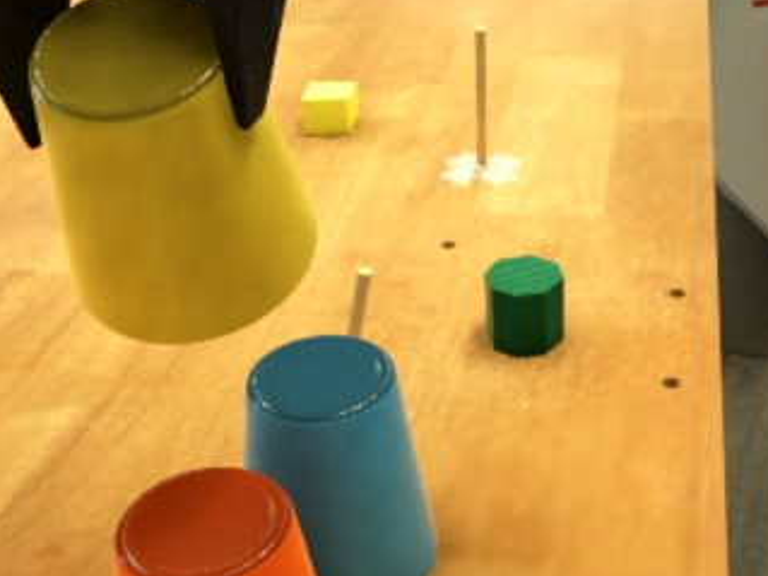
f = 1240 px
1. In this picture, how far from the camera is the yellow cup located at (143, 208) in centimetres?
33 cm
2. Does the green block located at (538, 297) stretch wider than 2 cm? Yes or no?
yes
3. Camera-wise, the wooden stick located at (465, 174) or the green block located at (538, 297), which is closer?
the green block
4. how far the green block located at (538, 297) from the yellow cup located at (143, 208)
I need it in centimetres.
29 cm
